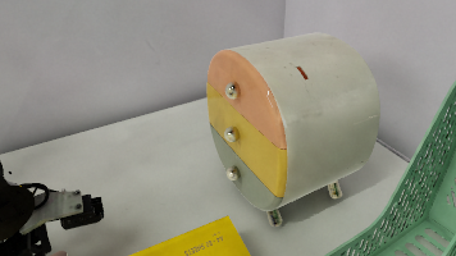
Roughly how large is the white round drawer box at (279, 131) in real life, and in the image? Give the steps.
Real span ≈ 26.9 cm
Edges: (214, 144), (380, 113)
Span in pixels = sqrt((380 - 214)^2 + (144 - 113)^2) = 169 px
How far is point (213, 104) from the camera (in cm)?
59.7
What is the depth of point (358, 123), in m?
0.494
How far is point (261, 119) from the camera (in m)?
0.460
